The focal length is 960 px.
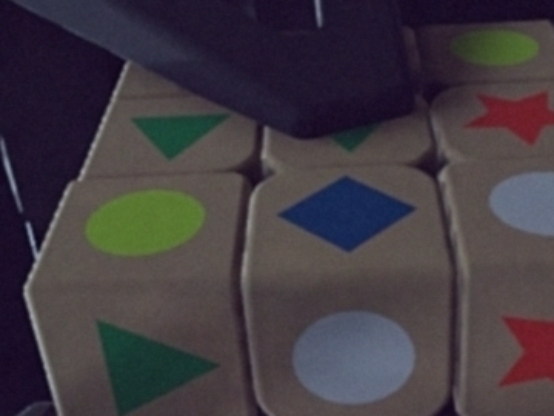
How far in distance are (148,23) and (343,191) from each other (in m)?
0.038

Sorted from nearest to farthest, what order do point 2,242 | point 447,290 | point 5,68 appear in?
1. point 447,290
2. point 5,68
3. point 2,242

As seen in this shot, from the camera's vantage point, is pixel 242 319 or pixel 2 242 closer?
pixel 242 319

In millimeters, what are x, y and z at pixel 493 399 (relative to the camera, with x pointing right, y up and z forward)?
(20, -18, 89)

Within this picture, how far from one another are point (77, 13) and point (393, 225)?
6.0 centimetres

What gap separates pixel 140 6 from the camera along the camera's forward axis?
117 mm

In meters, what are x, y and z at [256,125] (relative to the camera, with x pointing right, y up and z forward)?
(-0.002, 0.009, 0.107)

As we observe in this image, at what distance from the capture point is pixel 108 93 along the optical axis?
0.172m

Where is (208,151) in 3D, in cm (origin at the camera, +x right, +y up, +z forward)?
(-0.7, 0.6, 10.2)

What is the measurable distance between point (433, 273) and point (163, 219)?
0.085 feet

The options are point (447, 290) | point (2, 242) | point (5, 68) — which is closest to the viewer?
point (447, 290)

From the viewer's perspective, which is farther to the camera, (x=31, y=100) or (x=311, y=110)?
(x=31, y=100)

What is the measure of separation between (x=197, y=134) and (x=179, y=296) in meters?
0.027

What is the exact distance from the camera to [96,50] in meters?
0.168

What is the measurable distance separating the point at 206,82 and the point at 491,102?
0.107ft

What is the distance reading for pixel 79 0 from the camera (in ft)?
0.411

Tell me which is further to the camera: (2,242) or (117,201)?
(2,242)

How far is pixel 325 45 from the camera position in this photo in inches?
4.36

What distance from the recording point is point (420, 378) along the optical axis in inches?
3.44

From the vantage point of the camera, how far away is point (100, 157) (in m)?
0.103

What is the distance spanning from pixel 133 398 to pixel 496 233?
37mm

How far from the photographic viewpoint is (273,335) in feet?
0.280

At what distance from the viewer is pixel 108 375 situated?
0.290 ft
